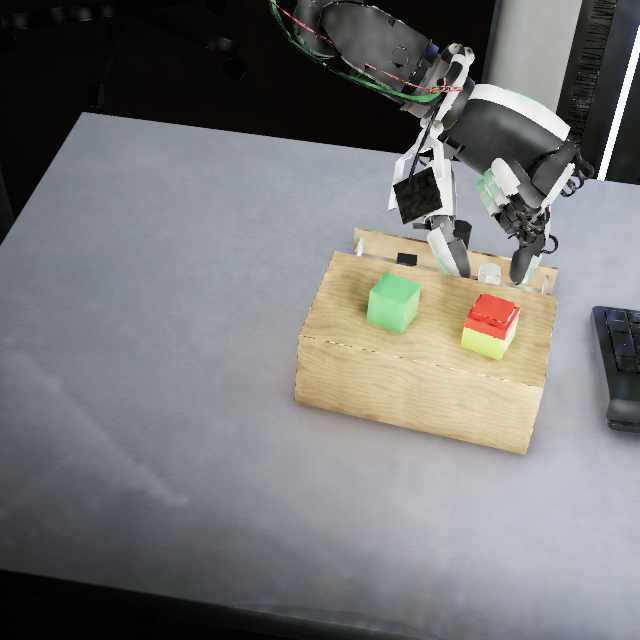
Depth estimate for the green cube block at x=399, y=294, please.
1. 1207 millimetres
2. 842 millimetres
2
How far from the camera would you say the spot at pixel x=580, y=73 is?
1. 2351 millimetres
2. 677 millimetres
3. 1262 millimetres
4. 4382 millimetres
3
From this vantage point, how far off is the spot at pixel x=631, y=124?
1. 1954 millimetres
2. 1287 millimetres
2
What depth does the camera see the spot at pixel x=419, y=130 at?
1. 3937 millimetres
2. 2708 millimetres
2
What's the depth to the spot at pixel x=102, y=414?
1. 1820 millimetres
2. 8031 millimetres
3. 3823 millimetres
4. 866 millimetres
4
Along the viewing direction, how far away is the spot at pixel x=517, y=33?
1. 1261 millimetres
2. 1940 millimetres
1
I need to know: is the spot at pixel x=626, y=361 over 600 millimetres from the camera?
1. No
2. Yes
2
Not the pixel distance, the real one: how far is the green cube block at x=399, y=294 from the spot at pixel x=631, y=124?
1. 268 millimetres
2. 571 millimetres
2
